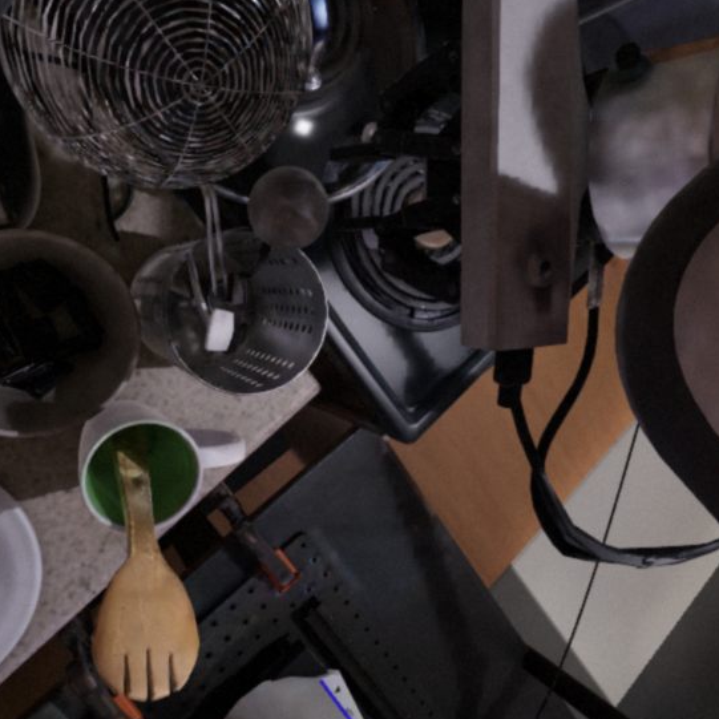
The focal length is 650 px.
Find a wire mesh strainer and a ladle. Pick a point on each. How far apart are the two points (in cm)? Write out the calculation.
Wire mesh strainer: pixel (255, 150), depth ≈ 36.8 cm
Ladle: pixel (287, 210), depth ≈ 43.2 cm
Gap in the image plane ≈ 2.0 cm
Depth gap = 43.2 - 36.8 = 6.4 cm
Straight-line distance = sqrt(gap in the image plane^2 + depth gap^2) = sqrt(2.0^2 + 6.4^2) = 6.7 cm
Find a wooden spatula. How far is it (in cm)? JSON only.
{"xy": [120, 629], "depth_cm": 39.2}
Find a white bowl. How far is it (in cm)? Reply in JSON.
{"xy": [104, 378], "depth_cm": 54.5}
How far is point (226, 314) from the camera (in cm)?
46.7
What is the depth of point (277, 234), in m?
0.441
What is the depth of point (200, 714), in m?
0.716
